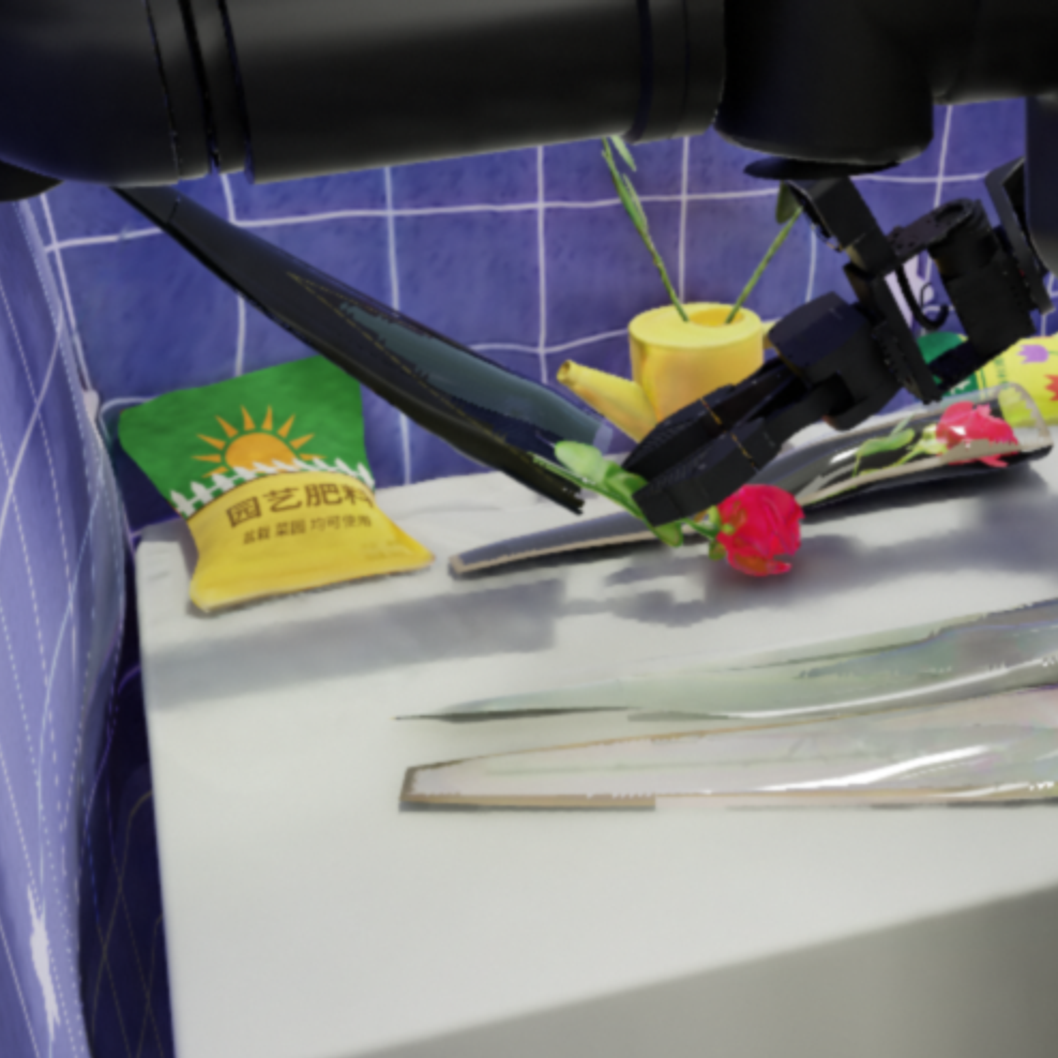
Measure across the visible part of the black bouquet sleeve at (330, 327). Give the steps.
True span ≈ 27.1 cm
Opposite edges: (184, 250), (599, 470)
Span in the image = √((599 − 184)² + (470 − 250)²) = 470 px
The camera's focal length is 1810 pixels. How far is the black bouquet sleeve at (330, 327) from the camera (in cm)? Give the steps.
Depth = focal length × true span / span in the image = 1810 × 27.1 / 470 = 104.4 cm
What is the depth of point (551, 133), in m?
0.64
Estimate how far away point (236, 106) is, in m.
0.59
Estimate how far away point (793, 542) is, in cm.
119.4
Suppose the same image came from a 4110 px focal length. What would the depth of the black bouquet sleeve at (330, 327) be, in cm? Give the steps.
Depth = focal length × true span / span in the image = 4110 × 27.1 / 470 = 237.0 cm
